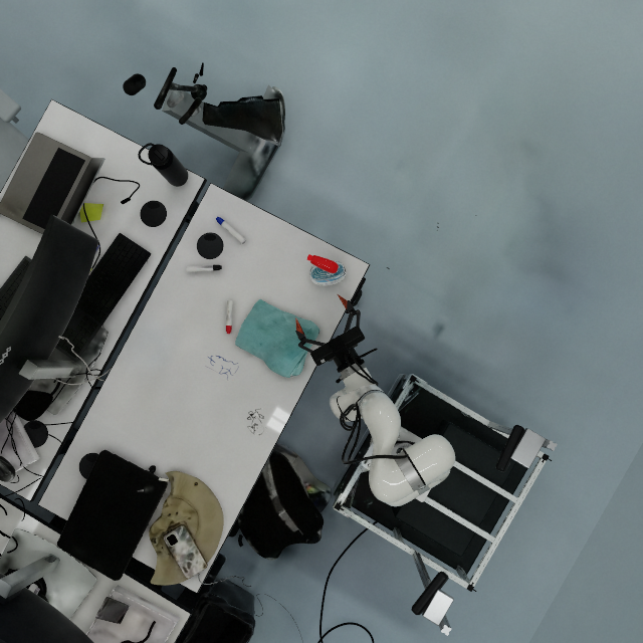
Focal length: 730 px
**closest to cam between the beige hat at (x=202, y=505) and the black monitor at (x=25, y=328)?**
The black monitor

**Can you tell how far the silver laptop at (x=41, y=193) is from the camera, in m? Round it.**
Approximately 2.5 m

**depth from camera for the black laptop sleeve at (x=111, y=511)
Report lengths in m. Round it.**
Approximately 2.3 m

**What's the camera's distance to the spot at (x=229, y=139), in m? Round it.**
Approximately 3.1 m

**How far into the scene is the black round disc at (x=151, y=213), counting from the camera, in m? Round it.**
Approximately 2.4 m

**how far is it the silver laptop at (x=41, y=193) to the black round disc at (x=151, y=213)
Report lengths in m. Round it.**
Approximately 0.4 m

